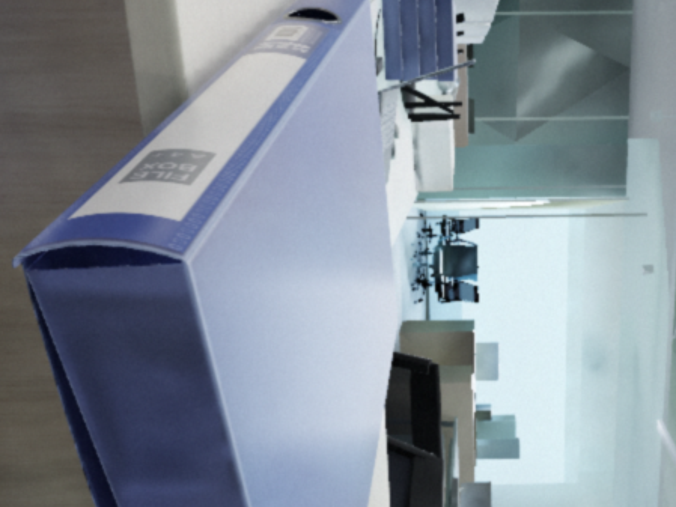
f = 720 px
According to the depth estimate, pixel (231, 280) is 19.5 cm from the camera.
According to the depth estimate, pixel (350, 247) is 36.0 cm from the camera.
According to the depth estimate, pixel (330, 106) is 32.1 cm from the camera.
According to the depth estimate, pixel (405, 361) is 157.3 cm from the camera.
